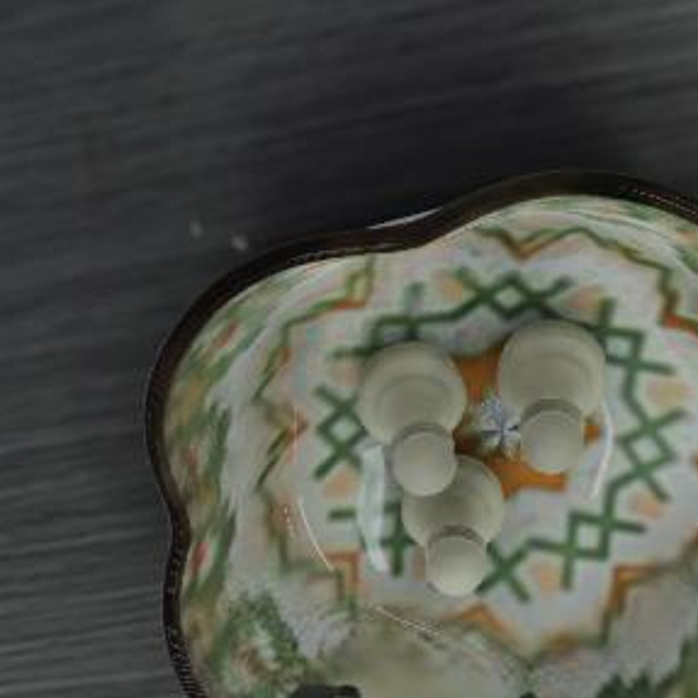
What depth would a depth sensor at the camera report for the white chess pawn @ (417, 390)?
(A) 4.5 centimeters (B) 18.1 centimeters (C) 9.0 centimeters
(B)

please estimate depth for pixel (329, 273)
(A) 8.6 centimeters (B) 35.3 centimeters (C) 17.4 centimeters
(C)

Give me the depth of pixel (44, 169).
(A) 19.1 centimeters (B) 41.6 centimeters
(A)

